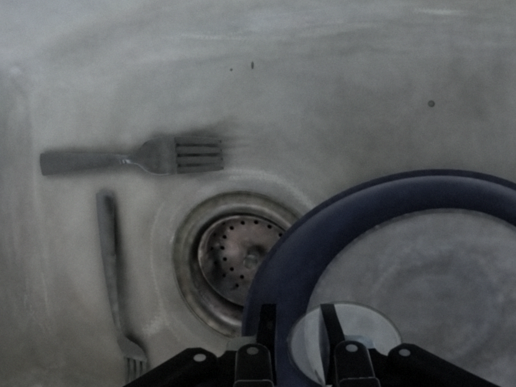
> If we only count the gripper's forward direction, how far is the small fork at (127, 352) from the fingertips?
8.8 centimeters
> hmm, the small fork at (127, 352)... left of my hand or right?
left
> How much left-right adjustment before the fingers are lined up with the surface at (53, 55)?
left 20.4 centimeters
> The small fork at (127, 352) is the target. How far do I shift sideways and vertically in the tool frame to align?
left 14.3 centimeters, down 9.4 centimeters
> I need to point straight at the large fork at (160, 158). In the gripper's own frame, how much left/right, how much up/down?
left 9.1 centimeters, up 7.6 centimeters
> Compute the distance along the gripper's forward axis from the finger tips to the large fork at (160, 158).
7.8 centimeters
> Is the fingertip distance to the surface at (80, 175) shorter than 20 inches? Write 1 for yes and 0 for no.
1
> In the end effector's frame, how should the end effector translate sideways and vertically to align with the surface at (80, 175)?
left 17.5 centimeters, up 6.1 centimeters
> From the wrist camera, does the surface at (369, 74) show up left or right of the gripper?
right
